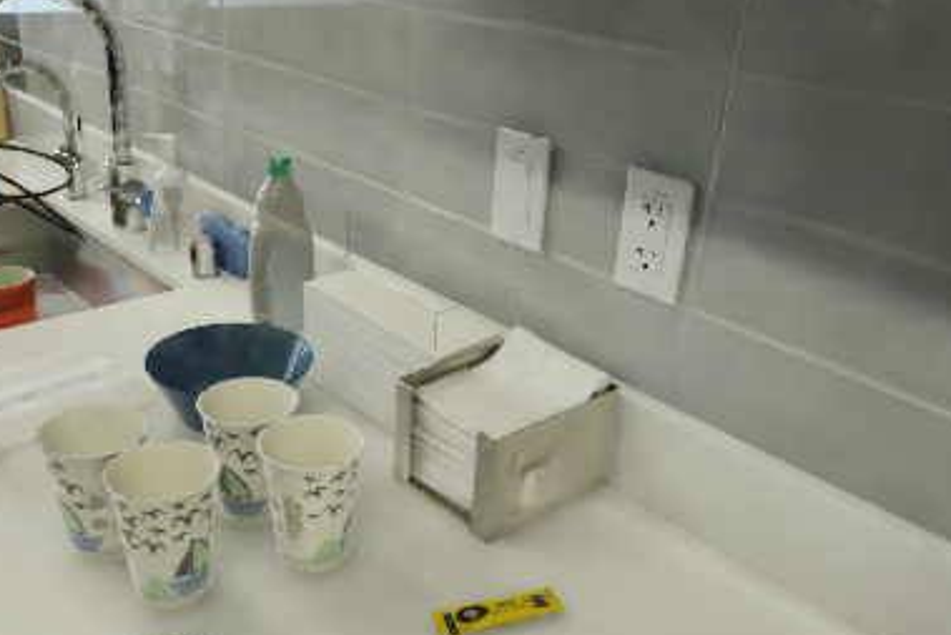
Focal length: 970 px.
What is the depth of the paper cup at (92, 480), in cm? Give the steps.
Real size ~ 13.3 cm
Edge pixels: (92, 404), (92, 561)
Size in the image = 561 - 404 = 157 px
Depth = focal length * real size / size in the image = 970 * 13.3 / 157 = 82.2 cm
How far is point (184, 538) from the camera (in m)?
0.741
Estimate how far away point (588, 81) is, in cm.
87.8
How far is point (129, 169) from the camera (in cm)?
151.2
